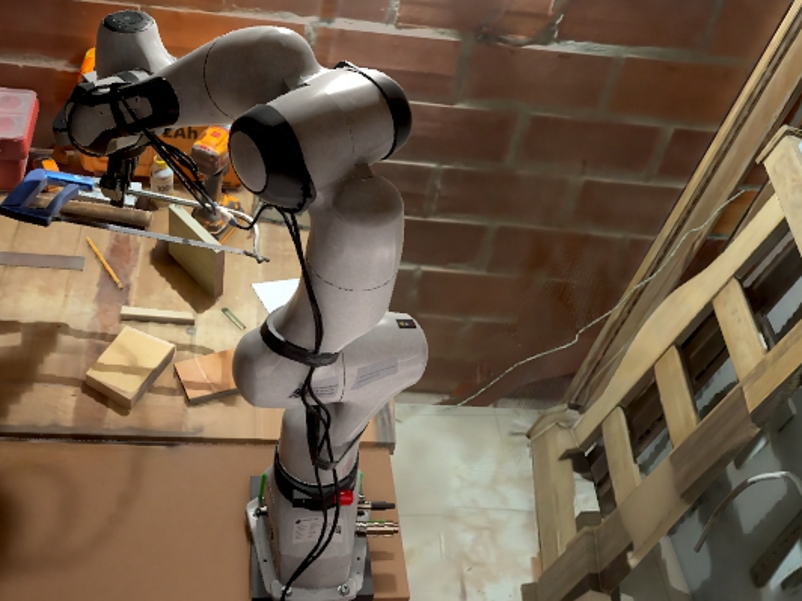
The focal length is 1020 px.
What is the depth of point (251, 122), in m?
1.06
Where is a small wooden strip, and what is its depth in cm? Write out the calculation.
Location: (133, 312)
Opposite edges: (120, 312), (194, 319)
Size in the image = √((194 − 120)² + (319 − 312)²) = 74 px
Real size ≈ 12.7 cm
Depth = focal length × real size / size in the image = 1020 × 12.7 / 74 = 175.1 cm
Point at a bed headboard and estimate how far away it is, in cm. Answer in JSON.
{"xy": [566, 544], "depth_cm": 228.0}
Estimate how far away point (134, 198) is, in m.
2.01
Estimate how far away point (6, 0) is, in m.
1.89
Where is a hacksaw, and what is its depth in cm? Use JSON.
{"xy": [18, 213], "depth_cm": 158.6}
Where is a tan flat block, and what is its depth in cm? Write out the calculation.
Location: (148, 357)
Opposite edges: (109, 346), (153, 383)
Size in the image = √((153 − 109)² + (383 − 346)²) = 57 px
Real size ≈ 9.9 cm
Depth = focal length × real size / size in the image = 1020 × 9.9 / 57 = 177.2 cm
